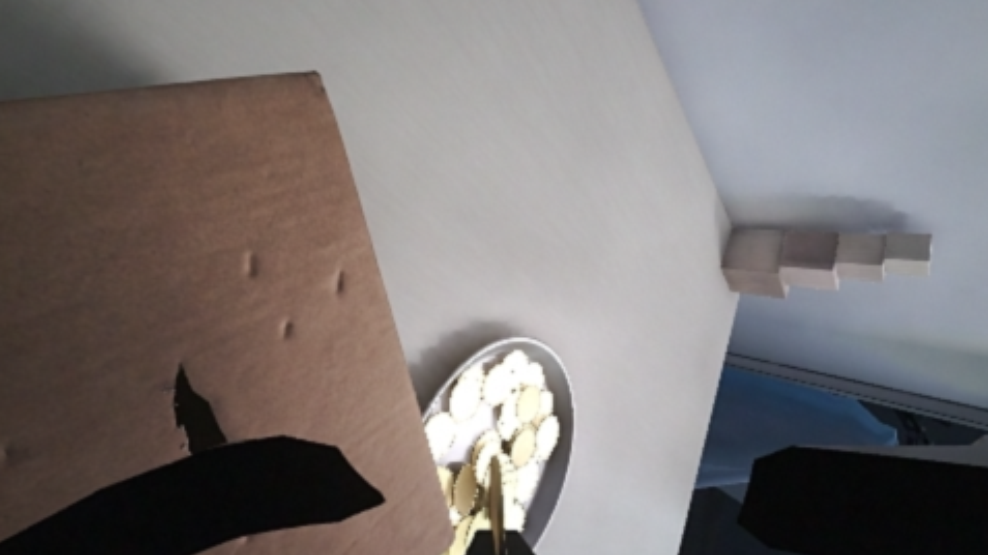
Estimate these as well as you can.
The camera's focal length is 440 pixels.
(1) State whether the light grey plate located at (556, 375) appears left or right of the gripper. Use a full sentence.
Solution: The side of the gripper that the light grey plate located at (556, 375) is on is the right.
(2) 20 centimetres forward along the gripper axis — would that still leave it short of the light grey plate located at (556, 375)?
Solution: Yes
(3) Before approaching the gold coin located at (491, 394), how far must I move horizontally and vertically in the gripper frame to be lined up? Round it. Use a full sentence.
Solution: In the end effector's frame, pointing the fingers straight at the gold coin located at (491, 394) calls for a shift of 2 centimetres right and 7 centimetres down.
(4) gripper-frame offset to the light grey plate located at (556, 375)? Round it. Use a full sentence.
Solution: The hand-frame displacement from the fingertips to the light grey plate located at (556, 375) is 8 centimetres right, 7 centimetres down and 28 centimetres forward.
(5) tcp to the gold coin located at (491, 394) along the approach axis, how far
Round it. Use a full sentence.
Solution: The along-axis distance from the fingertips to the gold coin located at (491, 394) works out to 23 centimetres.
